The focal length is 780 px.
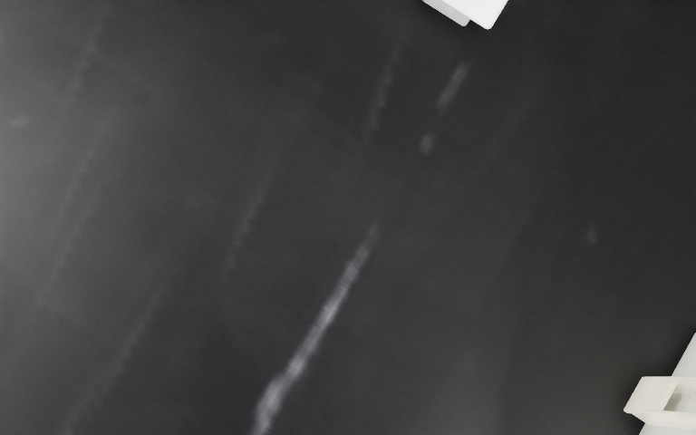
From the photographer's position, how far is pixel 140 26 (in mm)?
292

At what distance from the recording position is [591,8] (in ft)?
0.98

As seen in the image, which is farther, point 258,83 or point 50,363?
point 258,83

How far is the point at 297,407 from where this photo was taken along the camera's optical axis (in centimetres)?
26.6

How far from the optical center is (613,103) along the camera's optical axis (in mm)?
292

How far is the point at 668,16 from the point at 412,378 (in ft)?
0.56

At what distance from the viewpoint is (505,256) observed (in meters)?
0.28

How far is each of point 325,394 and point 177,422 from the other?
0.05 metres

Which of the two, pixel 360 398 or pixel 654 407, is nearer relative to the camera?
pixel 654 407

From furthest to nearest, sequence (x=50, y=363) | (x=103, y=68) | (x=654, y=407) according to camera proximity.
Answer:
(x=103, y=68) > (x=50, y=363) > (x=654, y=407)

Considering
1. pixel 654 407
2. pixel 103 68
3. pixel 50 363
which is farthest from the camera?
pixel 103 68

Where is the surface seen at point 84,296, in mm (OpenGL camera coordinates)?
(-92, -28, -271)

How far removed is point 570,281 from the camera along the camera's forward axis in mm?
278

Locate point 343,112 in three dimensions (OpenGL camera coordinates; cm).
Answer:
(-0.2, 3.9, -28.8)

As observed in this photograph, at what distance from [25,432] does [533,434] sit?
0.17 m

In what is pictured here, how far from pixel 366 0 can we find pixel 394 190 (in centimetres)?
7.6

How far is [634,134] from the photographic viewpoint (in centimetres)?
29.0

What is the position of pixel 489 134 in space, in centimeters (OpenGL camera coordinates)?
(5.3, 3.1, -28.8)

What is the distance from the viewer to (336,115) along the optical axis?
288 millimetres

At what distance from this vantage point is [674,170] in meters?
0.29

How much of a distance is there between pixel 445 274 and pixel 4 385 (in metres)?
0.16

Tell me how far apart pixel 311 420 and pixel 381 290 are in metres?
0.05
